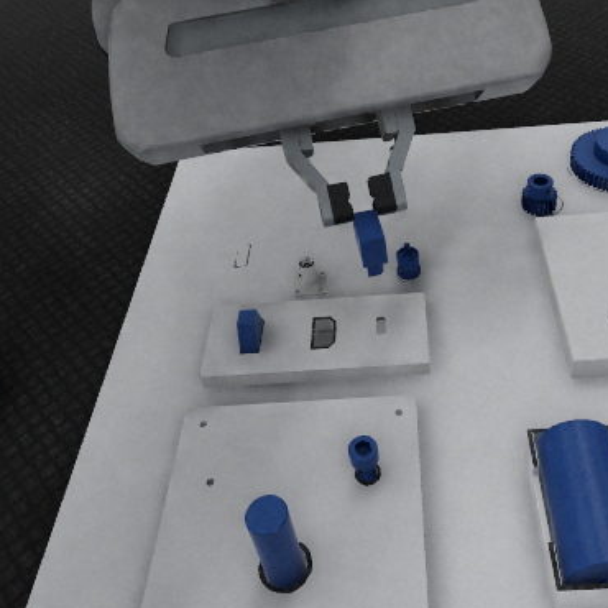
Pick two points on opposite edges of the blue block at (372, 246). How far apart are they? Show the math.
Physical span: about 3.0 cm
Opposite edges: (363, 212), (380, 274)
Span in the image = sqrt((380 - 363)^2 + (274 - 212)^2) = 64 px
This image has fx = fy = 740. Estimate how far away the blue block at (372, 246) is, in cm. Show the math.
Distance from the camera = focal length * physical span / span in the image = 740 * 3.0 / 64 = 34.7 cm
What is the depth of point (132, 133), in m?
0.32
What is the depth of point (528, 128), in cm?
51.7
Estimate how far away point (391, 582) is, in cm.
27.8
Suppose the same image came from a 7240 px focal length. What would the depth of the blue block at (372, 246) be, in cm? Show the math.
Distance from the camera = focal length * physical span / span in the image = 7240 * 3.0 / 64 = 339.4 cm
